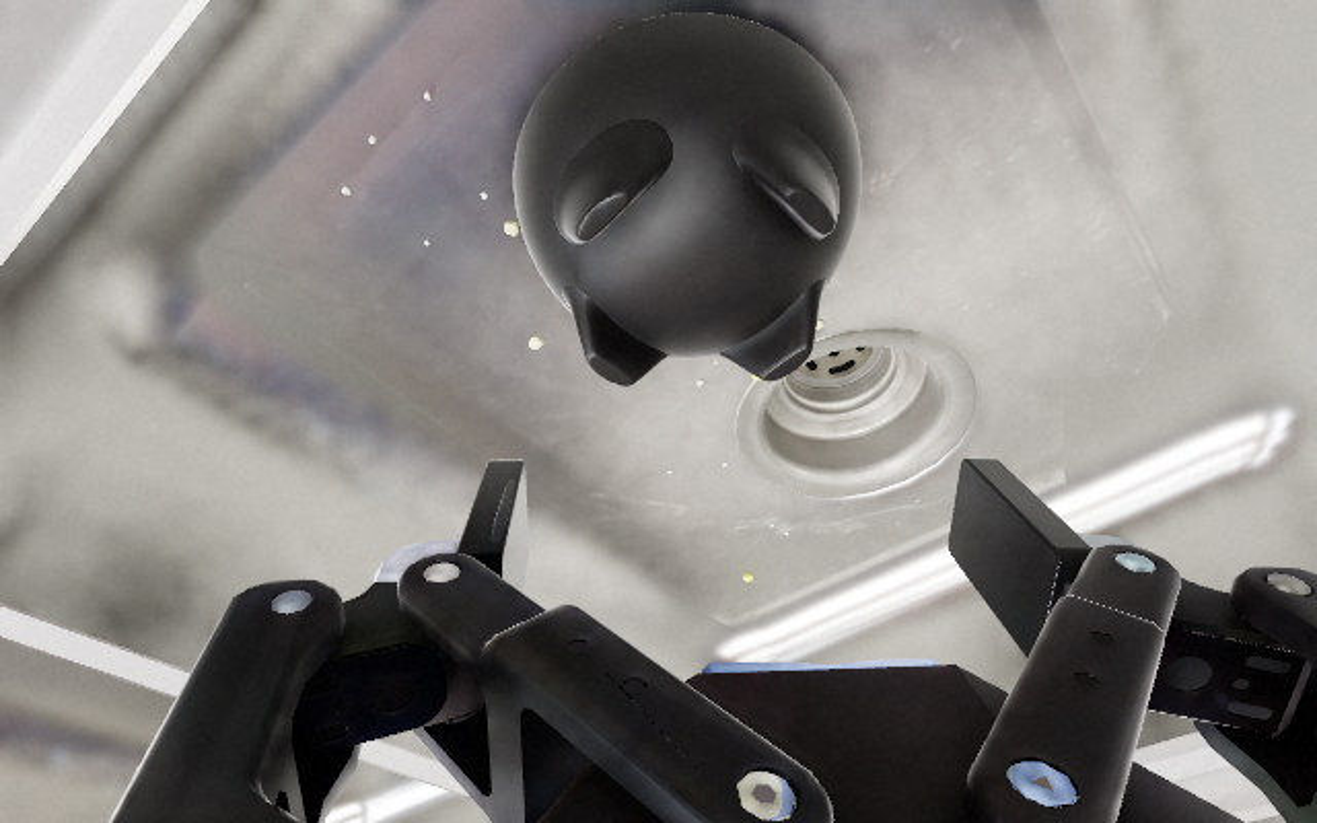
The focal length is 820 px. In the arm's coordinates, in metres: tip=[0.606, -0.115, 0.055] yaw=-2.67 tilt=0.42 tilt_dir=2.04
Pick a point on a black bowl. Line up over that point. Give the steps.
Black bowl: at (756, 147)
Spot straight below the gripper: (697, 229)
Gap right in the image ≈ 0.015 m
Gap up in the image ≈ 0.021 m
Image right, in the arm's axes = (cos(yaw), sin(yaw)) = (cos(-2.67), sin(-2.67)) = (-0.891, -0.454)
Image up, in the arm's axes = (-sin(yaw), cos(yaw)) = (0.454, -0.891)
Move = gap right * image right + gap up * image up = 0.015 * (-0.891, -0.454) + 0.021 * (0.454, -0.891) = (-0.004, -0.026) m
Target = tip + move = (0.606, -0.115) + (-0.004, -0.026) = (0.602, -0.141) m
Length of the move = sqrt((-0.004)^2 + (-0.026)^2) = 0.026 m
Lined up before the move (within 0.02 m)? 0.026 >= 0.02, so no
